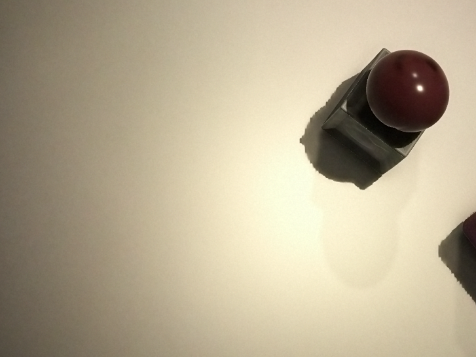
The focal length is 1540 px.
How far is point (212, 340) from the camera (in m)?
0.993
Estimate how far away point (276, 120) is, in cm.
103.9
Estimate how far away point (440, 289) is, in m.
1.044
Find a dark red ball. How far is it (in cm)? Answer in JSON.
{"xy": [410, 93], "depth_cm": 95.8}
